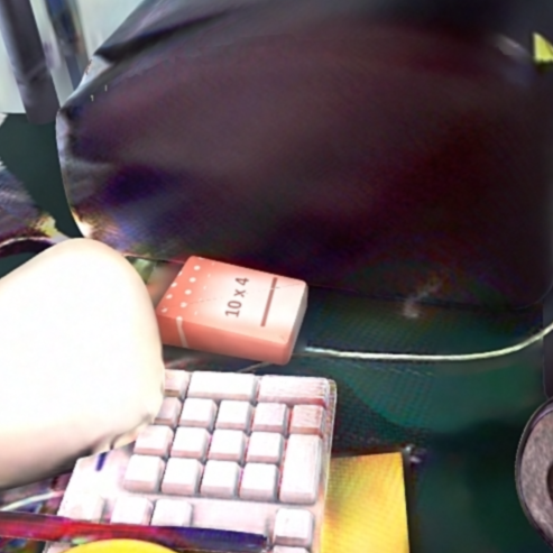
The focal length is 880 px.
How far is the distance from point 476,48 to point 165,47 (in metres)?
0.171

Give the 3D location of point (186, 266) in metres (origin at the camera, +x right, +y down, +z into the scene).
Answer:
(-0.054, -0.006, 0.527)

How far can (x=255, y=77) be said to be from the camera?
0.447m

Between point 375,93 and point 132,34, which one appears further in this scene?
point 132,34

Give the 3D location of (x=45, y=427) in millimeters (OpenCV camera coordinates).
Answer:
(-110, 72, 425)

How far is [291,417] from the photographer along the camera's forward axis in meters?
0.451

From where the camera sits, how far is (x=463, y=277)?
49.3 centimetres

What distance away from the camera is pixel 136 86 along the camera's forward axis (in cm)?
47.8

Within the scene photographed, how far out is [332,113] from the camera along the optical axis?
1.466 ft

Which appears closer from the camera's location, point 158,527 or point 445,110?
point 158,527

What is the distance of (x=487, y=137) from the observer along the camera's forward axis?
428 mm

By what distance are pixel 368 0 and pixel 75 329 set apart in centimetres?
22.1

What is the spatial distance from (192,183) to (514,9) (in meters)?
0.200

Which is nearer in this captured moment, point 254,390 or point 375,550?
point 375,550

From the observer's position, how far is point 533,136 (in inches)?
16.77

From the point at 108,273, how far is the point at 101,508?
131 mm

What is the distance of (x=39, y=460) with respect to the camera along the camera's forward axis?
0.436 metres
